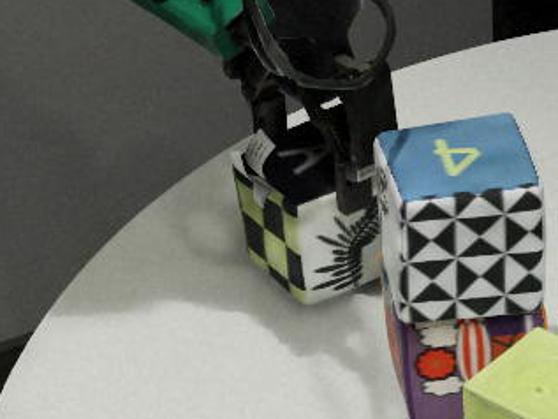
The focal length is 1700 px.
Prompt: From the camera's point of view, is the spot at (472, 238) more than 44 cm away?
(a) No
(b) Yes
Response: (b) Yes

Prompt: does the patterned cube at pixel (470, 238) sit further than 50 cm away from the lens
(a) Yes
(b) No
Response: (a) Yes

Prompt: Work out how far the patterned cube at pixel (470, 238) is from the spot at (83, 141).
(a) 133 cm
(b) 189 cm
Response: (a) 133 cm

